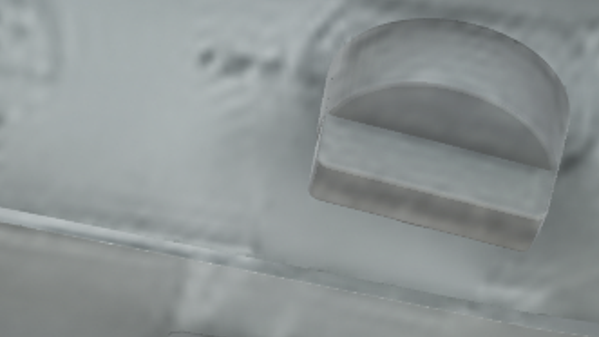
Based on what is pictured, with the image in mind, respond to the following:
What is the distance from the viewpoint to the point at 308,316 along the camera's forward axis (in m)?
0.36

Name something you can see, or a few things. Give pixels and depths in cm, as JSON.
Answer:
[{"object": "oven knob", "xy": [435, 113], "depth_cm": 28.1}]

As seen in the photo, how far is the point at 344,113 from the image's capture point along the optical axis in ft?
0.94

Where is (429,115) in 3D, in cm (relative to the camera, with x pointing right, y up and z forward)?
(2.1, 0.9, 28.2)

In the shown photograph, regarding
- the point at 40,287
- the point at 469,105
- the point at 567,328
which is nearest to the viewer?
the point at 469,105

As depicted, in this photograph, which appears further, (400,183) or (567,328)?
(567,328)

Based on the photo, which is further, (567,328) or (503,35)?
(567,328)

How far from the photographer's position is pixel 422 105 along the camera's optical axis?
28.0 centimetres

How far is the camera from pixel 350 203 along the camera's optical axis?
0.947ft

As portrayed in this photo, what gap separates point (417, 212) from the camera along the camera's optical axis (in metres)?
0.29

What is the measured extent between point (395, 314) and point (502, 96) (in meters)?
0.09

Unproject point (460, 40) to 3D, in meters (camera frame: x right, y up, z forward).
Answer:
(0.026, 0.020, 0.280)

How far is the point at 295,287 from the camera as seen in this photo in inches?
13.82

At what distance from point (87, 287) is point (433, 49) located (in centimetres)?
11.8

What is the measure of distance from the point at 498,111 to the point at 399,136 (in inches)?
0.71

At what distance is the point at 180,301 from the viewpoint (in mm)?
365

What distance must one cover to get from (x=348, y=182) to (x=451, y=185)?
0.65 inches

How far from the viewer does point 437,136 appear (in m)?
0.29
